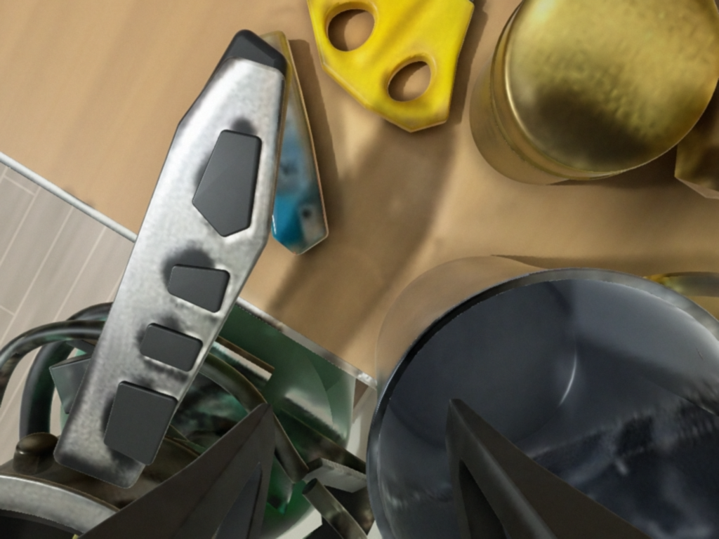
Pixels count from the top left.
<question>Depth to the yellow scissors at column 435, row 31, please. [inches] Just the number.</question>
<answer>6.3</answer>
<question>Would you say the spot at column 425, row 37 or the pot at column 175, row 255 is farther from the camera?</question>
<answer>spot at column 425, row 37</answer>
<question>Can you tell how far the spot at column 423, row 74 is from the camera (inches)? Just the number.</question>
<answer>6.7</answer>
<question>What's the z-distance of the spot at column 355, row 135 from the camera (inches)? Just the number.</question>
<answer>6.9</answer>
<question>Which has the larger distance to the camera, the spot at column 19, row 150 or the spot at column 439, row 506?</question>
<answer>spot at column 19, row 150</answer>
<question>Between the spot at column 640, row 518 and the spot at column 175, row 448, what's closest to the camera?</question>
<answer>spot at column 640, row 518</answer>
